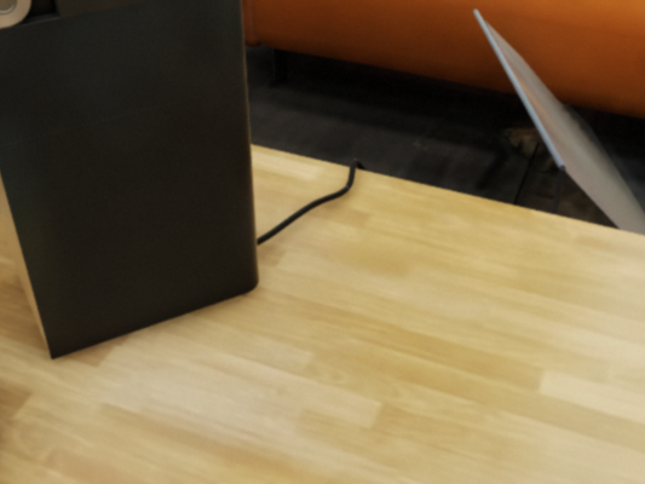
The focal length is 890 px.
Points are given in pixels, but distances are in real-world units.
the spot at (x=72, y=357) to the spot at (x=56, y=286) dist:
2.9 inches
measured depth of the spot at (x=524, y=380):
26.7 inches
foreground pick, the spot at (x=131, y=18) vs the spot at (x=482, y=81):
the spot at (x=131, y=18)
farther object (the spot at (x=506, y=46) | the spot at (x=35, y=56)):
the spot at (x=506, y=46)
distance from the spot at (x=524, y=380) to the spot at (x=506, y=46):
55.1 inches
